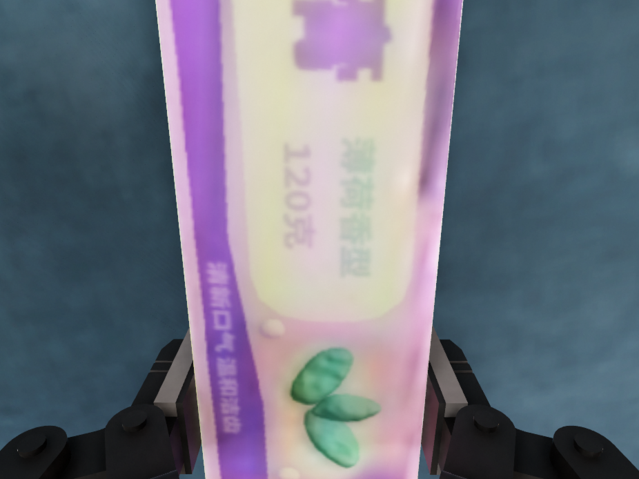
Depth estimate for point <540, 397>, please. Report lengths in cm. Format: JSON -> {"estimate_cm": 18.0}
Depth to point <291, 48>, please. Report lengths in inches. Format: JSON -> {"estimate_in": 3.3}
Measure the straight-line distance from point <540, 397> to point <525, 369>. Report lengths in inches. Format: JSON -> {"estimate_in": 0.6}
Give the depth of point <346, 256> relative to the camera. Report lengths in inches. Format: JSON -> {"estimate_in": 3.9}
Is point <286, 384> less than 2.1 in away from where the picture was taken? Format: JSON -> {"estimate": false}
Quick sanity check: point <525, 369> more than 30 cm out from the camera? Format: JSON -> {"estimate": false}
